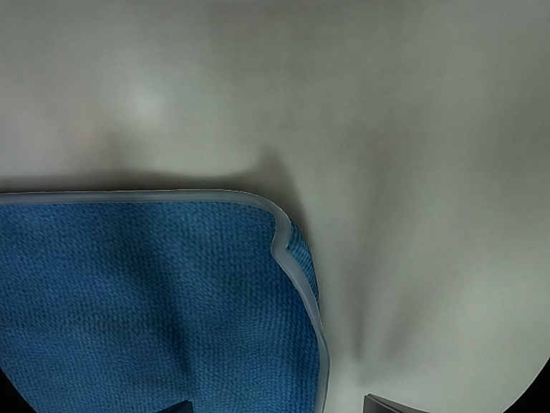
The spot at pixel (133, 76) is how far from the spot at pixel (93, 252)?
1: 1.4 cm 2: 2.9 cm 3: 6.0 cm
3: 6.0 cm

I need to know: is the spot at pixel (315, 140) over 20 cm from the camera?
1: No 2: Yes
1: No

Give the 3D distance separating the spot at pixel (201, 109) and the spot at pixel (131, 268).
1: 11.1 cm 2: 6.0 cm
2: 6.0 cm

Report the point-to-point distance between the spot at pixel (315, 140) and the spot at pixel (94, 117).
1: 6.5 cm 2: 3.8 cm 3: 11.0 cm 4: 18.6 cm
1: 6.5 cm

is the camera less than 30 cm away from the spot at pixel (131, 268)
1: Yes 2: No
1: Yes

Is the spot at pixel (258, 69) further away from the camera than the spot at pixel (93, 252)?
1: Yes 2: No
2: No

